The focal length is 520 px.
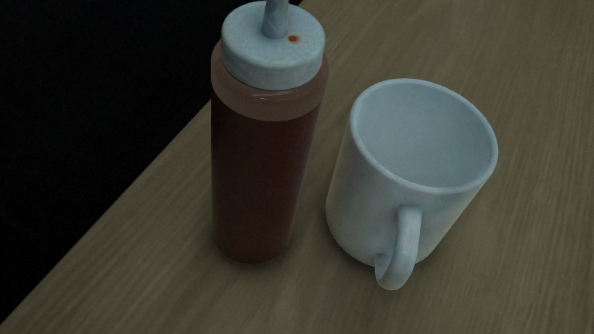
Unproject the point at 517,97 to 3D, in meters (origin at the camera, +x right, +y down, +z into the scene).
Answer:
(0.182, -0.057, 0.430)

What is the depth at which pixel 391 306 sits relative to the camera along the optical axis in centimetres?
30.4

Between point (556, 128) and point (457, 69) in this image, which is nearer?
point (556, 128)

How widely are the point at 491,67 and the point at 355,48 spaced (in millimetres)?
120

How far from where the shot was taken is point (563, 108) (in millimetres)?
430

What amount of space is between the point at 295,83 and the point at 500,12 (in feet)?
1.25

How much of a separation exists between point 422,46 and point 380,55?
0.142 ft

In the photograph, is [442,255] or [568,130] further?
[568,130]

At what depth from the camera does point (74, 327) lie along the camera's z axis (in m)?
0.27

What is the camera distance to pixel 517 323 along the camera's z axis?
308 mm

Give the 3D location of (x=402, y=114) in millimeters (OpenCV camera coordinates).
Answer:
(63, -31, 309)

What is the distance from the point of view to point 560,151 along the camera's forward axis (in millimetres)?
399

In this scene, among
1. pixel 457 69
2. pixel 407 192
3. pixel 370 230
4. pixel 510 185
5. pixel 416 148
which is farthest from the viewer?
pixel 457 69

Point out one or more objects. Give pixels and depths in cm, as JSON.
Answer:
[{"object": "squeeze bottle", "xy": [272, 140], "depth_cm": 21.5}, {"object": "white cup", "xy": [406, 150], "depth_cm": 33.1}]

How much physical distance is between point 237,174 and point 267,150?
2.5cm

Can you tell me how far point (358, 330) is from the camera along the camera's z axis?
0.29 m

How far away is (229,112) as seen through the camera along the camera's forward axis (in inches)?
8.24

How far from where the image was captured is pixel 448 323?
30.2cm
